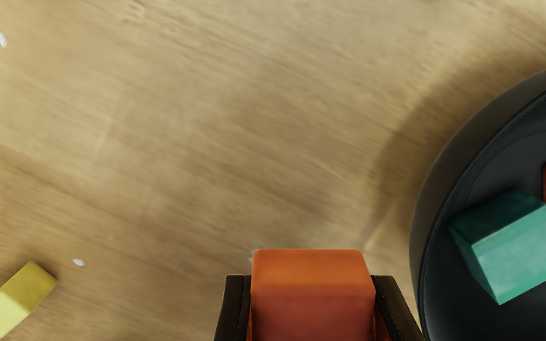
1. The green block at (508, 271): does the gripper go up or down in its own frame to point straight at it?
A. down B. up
A. down
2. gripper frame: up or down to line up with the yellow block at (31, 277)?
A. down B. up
A. down
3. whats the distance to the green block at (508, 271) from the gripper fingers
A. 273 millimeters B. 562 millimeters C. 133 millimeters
C. 133 millimeters
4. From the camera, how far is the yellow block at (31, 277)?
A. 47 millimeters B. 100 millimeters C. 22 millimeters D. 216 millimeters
D. 216 millimeters
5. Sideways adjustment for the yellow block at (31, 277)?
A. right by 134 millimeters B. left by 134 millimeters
B. left by 134 millimeters
